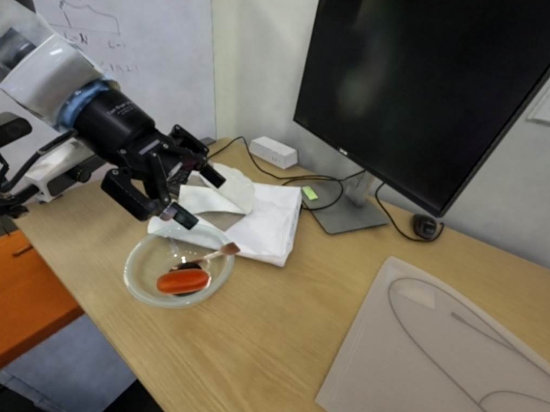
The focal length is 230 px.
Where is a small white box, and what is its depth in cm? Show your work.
Position in the image: (259, 148)
Edge pixels: (250, 141), (298, 162)
Span in pixels = √((298 − 250)² + (162 − 141)²) = 52 px
Physical span ≈ 20.4 cm
Depth = focal length × physical span / span in pixels = 230 × 20.4 / 52 = 90.2 cm
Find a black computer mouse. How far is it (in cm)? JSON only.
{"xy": [423, 228], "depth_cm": 61.5}
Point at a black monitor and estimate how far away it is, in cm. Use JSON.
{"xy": [467, 35], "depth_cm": 33.8}
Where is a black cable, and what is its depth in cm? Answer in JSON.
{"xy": [315, 209], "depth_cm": 65.3}
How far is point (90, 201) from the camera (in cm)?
60.6
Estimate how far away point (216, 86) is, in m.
1.044
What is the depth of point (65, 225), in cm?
53.5
